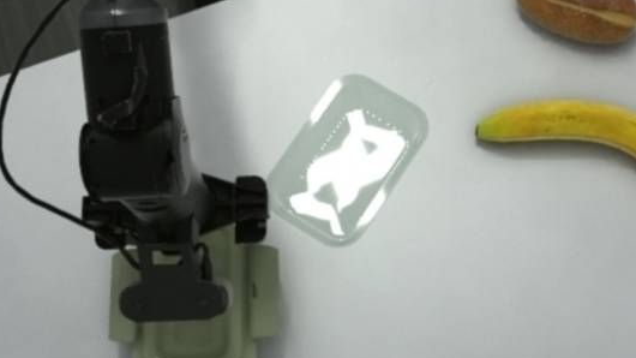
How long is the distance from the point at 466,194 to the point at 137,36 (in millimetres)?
404

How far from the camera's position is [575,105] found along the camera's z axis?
3.215 feet

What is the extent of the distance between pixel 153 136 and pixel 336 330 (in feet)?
1.072

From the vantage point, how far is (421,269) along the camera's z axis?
38.21 inches

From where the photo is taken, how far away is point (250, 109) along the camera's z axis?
1.031 metres

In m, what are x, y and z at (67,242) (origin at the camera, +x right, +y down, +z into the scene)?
(-0.224, 0.056, 1.000)

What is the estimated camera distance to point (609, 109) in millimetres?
975

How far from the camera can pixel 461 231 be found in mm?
980

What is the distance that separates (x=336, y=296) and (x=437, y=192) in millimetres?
131

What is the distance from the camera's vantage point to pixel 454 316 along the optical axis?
95.5 cm

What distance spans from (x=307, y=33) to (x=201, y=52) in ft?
0.340

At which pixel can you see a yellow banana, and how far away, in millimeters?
(599, 123), 970 millimeters

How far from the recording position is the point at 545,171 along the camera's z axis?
993 millimetres

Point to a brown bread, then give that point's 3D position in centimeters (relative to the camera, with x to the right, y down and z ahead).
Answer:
[594, 5], at (25.3, -15.9, 99.2)

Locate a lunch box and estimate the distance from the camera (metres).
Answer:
[331,156], 1.005 metres

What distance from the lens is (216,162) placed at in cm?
101.6

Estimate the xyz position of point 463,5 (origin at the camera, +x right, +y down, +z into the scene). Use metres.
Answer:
(0.141, -0.168, 1.053)
